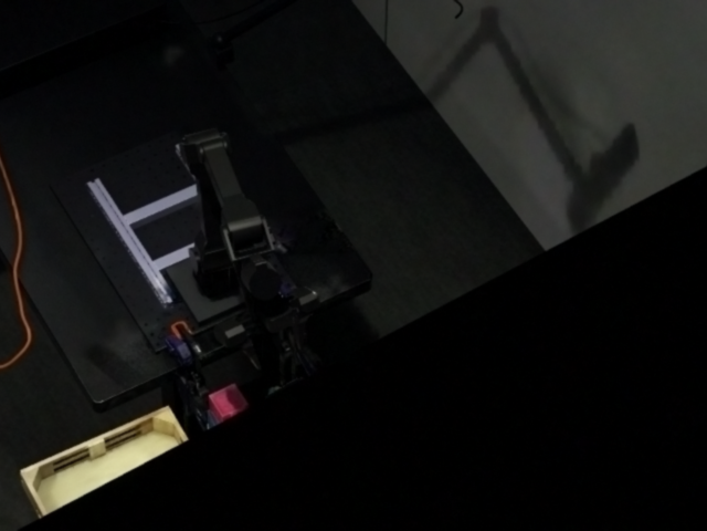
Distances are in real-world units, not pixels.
For the log: distance between the spot at pixel (440, 220) and the spot at pixel (572, 222)?
0.39 m

Along the viewing direction, how far away is the spot at pixel (24, 209)?
5.00 m

Compare the depth of the spot at pixel (31, 258) and the spot at pixel (572, 222); which is closer to the camera?
the spot at pixel (31, 258)

Give the depth of the spot at pixel (90, 389) relative to the camera.
4.75 m

